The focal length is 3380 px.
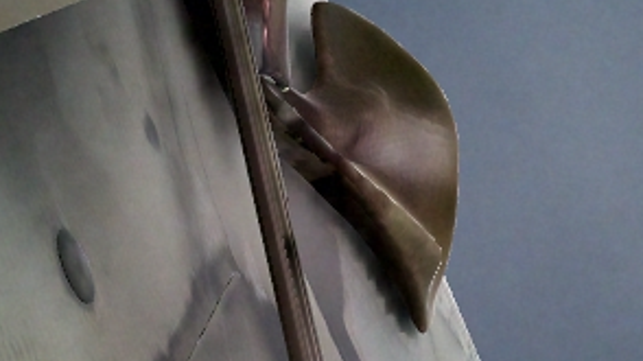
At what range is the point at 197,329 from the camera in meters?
0.578

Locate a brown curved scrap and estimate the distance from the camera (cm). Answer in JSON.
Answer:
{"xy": [377, 114], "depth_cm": 71.1}

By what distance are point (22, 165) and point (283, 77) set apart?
0.149m

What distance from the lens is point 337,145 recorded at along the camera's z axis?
2.295ft

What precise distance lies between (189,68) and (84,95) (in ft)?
0.227

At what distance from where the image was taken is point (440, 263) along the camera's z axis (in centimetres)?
71.6

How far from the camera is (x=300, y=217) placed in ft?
2.208

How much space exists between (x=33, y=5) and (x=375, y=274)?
0.810 ft

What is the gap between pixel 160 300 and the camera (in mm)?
564

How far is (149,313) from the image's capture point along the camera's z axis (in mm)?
556

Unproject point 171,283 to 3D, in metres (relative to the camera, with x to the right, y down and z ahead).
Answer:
(-0.025, 0.017, 0.573)

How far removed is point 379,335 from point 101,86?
14.1 cm

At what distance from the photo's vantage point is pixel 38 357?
0.498 m

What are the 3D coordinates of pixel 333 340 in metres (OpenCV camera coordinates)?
(0.002, 0.031, 0.660)

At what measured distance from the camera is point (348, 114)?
0.701 metres
